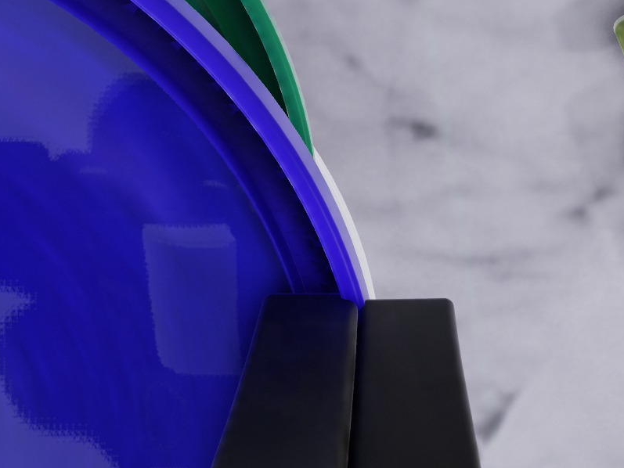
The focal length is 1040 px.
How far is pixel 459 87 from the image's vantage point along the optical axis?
8.99 inches

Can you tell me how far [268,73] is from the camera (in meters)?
0.10

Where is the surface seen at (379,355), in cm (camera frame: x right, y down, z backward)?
(0.4, 0.8, -6.8)

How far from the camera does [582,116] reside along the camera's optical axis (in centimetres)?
22.9

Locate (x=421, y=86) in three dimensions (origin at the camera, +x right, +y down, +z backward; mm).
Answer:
(24, -32, -229)

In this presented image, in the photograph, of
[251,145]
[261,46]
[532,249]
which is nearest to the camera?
[251,145]

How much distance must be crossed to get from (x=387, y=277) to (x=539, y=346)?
40mm

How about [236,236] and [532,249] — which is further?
[532,249]

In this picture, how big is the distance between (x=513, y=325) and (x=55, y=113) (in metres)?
0.18

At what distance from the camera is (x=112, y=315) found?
81 millimetres

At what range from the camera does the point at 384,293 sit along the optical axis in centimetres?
24.3

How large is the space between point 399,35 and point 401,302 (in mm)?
157

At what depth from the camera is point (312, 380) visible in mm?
63

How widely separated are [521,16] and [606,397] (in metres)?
0.09

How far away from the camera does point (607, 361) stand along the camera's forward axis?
246 mm

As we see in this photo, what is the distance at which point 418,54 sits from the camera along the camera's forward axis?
0.744 feet

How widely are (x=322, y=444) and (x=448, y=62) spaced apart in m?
0.18

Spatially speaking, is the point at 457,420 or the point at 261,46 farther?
the point at 261,46

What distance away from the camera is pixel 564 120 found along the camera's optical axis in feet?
0.75

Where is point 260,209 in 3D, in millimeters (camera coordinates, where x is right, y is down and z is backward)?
(-4, -2, -80)

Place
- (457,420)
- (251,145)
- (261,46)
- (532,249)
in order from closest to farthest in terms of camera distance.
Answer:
(457,420), (251,145), (261,46), (532,249)

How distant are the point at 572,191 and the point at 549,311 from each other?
0.097 feet
